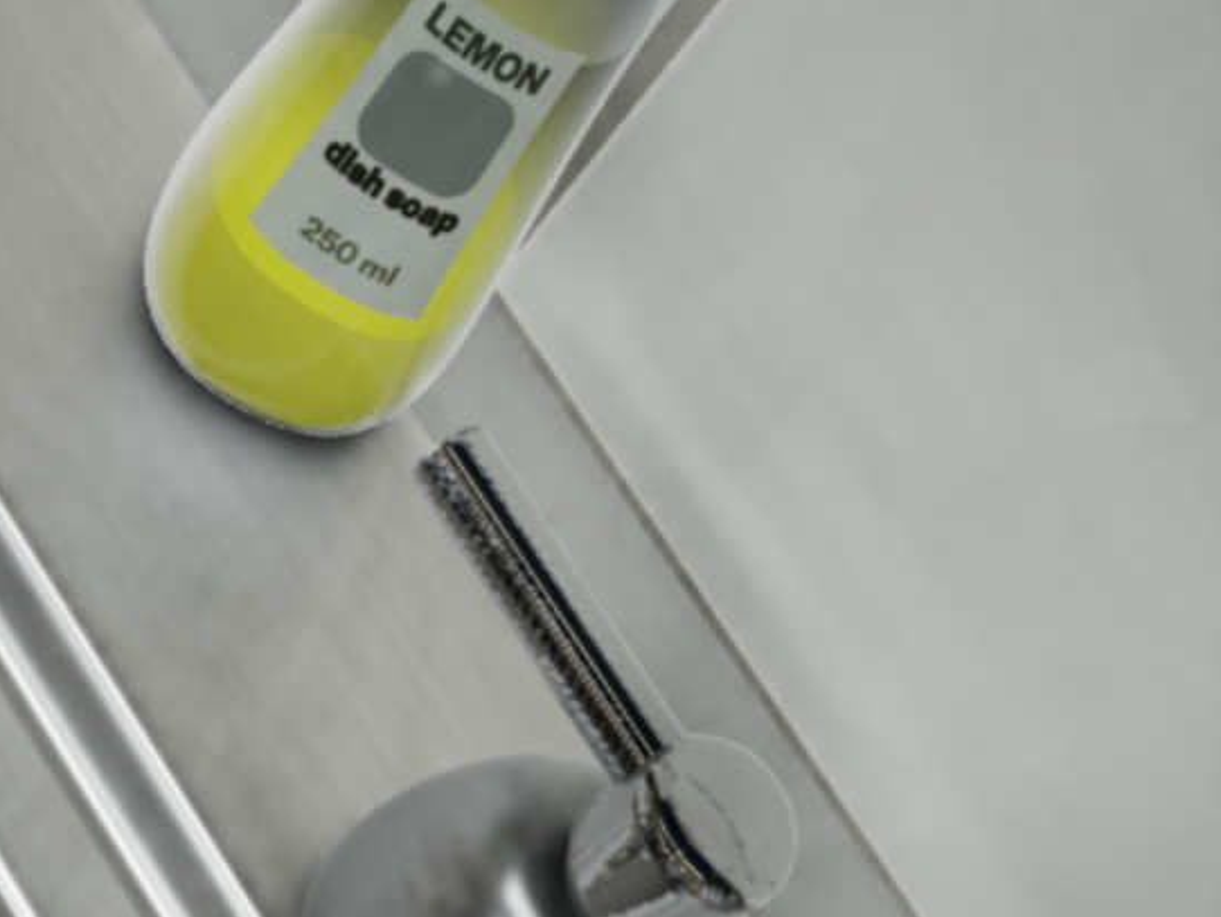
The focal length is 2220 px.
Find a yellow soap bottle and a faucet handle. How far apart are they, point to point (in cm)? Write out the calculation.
Yellow soap bottle: pixel (336, 201), depth ≈ 30.7 cm
Faucet handle: pixel (672, 875), depth ≈ 26.4 cm
Offset in the image plane ≈ 9.8 cm
Depth offset = 30.7 - 26.4 = 4.3 cm
Straight-line distance = √(offset in the image plane² + depth offset²) = √(9.8² + 4.3²) = 10.7 cm
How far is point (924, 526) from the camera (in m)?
0.335
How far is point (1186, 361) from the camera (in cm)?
29.4
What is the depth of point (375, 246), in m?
0.310
